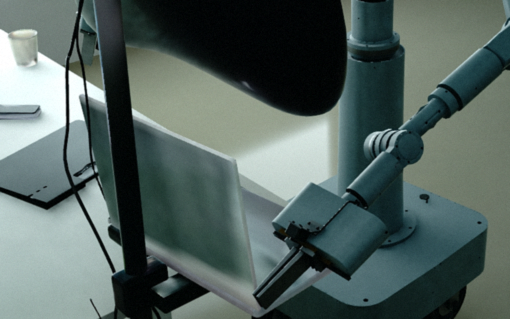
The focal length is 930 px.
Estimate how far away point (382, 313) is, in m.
2.229
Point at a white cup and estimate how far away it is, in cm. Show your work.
Position in the image: (22, 54)
Edges: (21, 29), (23, 67)
Size in the image = √((23 − 21)² + (67 − 29)²) = 38 px
True size ≈ 10.9 cm
Distance = focal length × true size / size in the image = 930 × 10.9 / 38 = 266.8 cm
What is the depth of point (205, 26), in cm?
118.8
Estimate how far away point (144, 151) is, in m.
1.344
